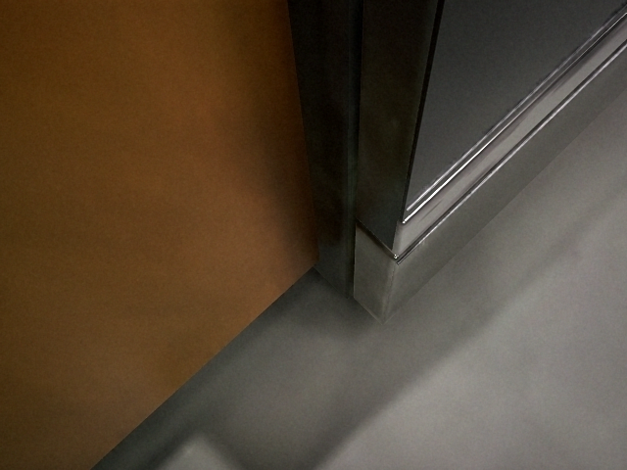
How far back from the point at (331, 134) is the point at (611, 214) along the optical axis?
A) 20.6cm
B) 35.9cm

B)

30cm — is the point at (141, 460) closer than that to the camera?
A) Yes
B) No

B)

From the camera, how far is the point at (518, 379)?
A) 41.2cm
B) 73.8cm
C) 132.4cm
D) 237.3cm

B)

Please report the distance between the lens and the point at (537, 141).
A) 110.6cm
B) 60.4cm

B)

What's the distance from my viewpoint to the point at (496, 285)?
A) 234.0cm
B) 134.8cm
C) 406.2cm
D) 77.6cm

D)

